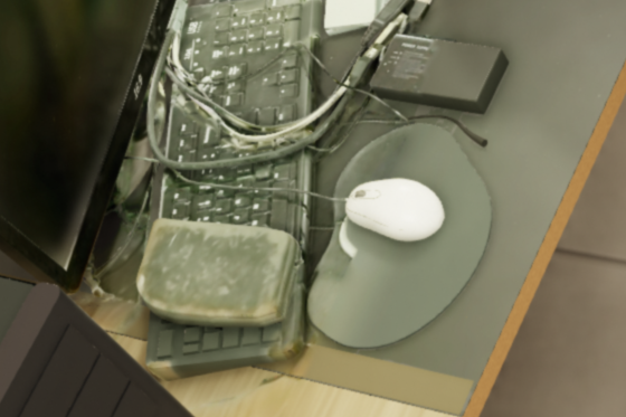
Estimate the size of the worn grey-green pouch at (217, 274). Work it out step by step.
Real size ≈ 14.9 cm
Endpoints: (139, 268), (295, 281)
Size in pixels = √((295 − 139)² + (281 − 268)²) = 157 px
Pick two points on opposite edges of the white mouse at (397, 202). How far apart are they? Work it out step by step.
Real size ≈ 5.6 cm
Endpoints: (385, 235), (407, 178)
Size in pixels = √((407 − 385)² + (235 − 178)²) = 61 px
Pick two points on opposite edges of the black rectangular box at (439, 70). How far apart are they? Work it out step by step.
Real size ≈ 7.1 cm
Endpoints: (433, 107), (445, 38)
Size in pixels = √((445 − 433)² + (107 − 38)²) = 70 px
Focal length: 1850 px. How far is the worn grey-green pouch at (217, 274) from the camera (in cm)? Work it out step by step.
Depth = focal length × real size ÷ size in pixels = 1850 × 14.9 ÷ 157 = 175.6 cm
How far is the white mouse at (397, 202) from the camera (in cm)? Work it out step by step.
Depth = focal length × real size ÷ size in pixels = 1850 × 5.6 ÷ 61 = 169.8 cm
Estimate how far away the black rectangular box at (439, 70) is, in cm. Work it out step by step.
Depth = focal length × real size ÷ size in pixels = 1850 × 7.1 ÷ 70 = 187.6 cm
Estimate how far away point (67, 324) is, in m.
1.314
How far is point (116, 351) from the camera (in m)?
1.363
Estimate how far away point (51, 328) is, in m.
1.300
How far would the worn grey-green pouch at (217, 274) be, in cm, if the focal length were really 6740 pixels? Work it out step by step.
Depth = focal length × real size ÷ size in pixels = 6740 × 14.9 ÷ 157 = 639.7 cm
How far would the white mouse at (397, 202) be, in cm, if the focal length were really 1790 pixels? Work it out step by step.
Depth = focal length × real size ÷ size in pixels = 1790 × 5.6 ÷ 61 = 164.3 cm
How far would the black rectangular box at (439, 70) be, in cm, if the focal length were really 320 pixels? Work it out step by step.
Depth = focal length × real size ÷ size in pixels = 320 × 7.1 ÷ 70 = 32.5 cm
